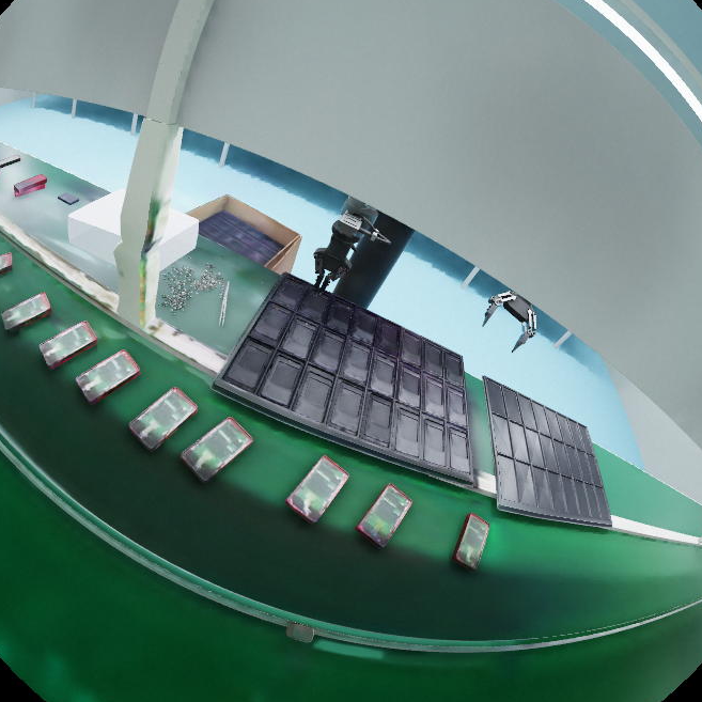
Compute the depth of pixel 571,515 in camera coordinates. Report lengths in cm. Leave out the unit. 69.1
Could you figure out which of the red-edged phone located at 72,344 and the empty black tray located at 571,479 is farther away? empty black tray
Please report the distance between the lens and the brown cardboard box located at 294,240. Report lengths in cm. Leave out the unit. 129.0
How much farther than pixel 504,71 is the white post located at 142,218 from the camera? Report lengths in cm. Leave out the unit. 17.7
